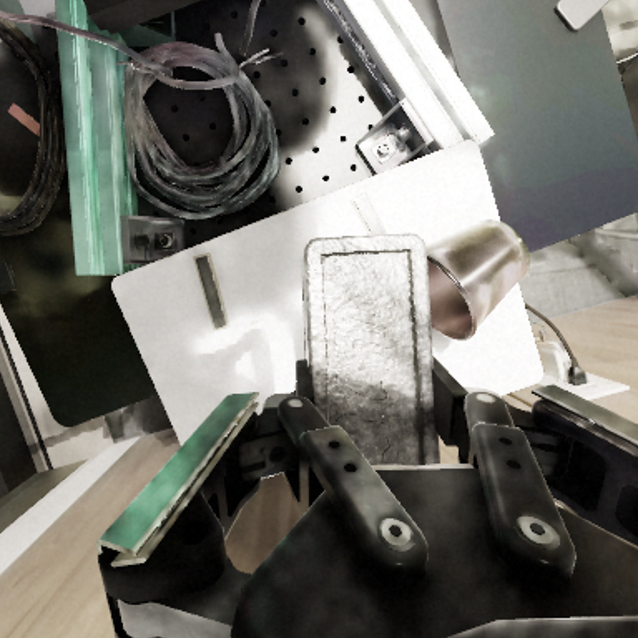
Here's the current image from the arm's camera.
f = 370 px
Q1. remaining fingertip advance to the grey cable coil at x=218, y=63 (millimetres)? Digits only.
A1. 183

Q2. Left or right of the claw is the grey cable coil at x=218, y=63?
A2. left

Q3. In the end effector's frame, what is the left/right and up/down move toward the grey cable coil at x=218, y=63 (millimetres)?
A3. left 91 / up 183

